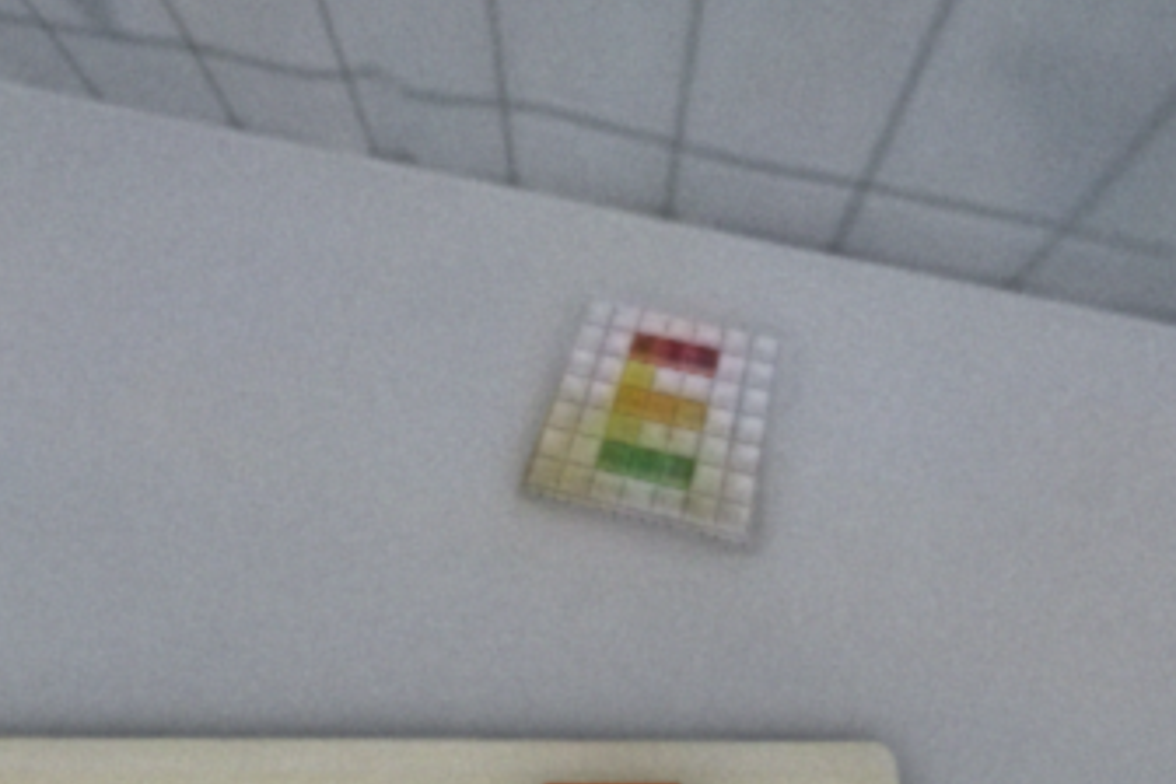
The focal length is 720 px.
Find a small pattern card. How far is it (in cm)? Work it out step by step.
Pixel: (649, 404)
Edge pixels: (553, 391), (765, 441)
Size in pixels = √((765 − 553)² + (441 − 391)²) = 218 px
Real size ≈ 5.0 cm
Distance from the camera = focal length × real size ÷ size in pixels = 720 × 5.0 ÷ 218 = 16.5 cm
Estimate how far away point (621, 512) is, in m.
0.154
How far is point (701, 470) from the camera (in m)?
0.159
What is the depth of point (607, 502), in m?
0.155
